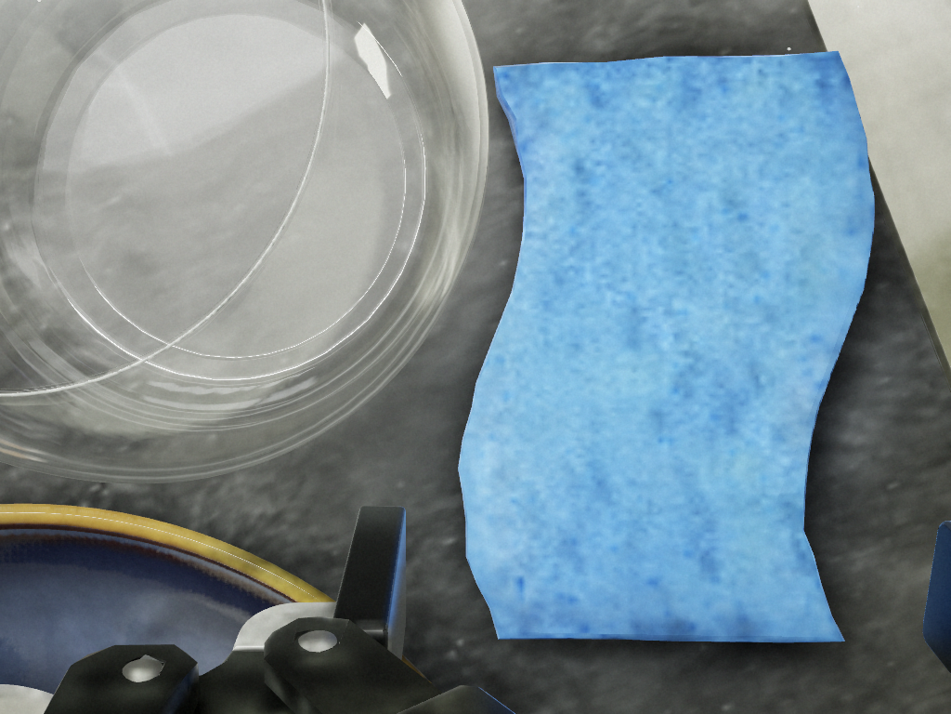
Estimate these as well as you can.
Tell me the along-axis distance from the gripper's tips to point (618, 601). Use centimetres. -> About 2 centimetres
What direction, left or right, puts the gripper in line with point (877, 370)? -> Right
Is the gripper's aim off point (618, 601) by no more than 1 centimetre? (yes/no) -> No
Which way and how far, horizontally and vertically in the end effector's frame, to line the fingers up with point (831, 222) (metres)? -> Right 0.04 metres; up 0.05 metres
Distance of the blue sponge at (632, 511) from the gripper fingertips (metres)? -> About 0.03 metres
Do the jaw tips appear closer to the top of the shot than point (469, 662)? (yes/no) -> Yes
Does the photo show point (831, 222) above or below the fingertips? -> Above
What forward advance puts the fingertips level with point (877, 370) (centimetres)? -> About 5 centimetres
